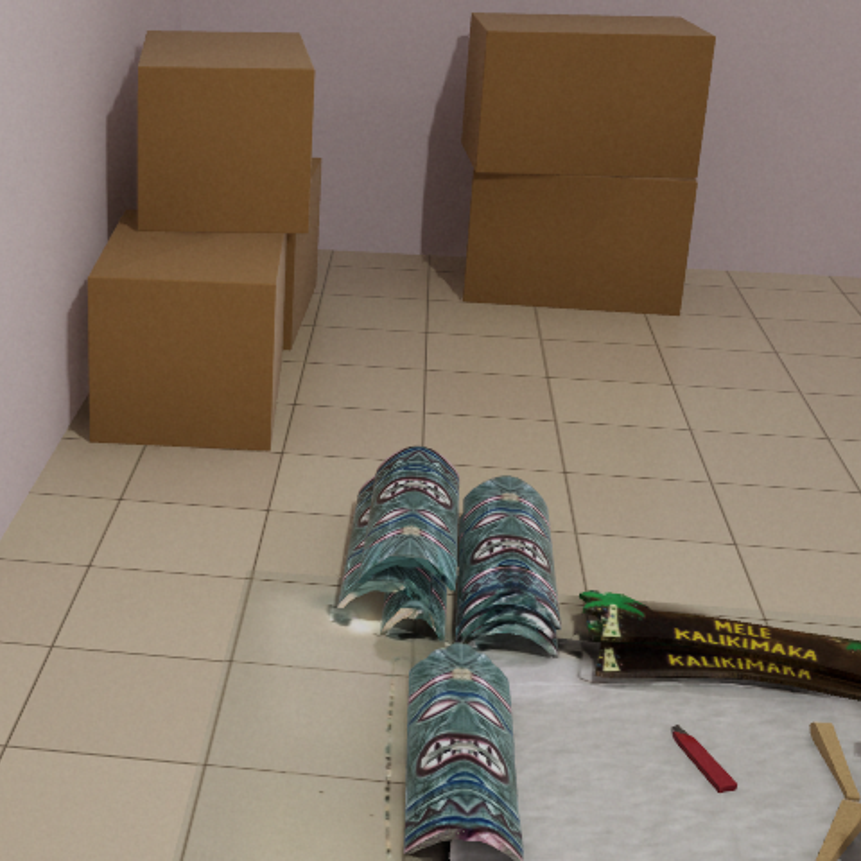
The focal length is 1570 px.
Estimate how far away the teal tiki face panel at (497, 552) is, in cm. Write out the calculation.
True span ≈ 16.0 cm
Endpoints: (462, 552), (552, 552)
Apparent span = 552 - 462 = 90 px
Depth = focal length × true span / apparent span = 1570 × 16.0 / 90 = 279.1 cm
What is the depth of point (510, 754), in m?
2.320
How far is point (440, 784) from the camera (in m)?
2.184
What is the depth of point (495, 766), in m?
2.241
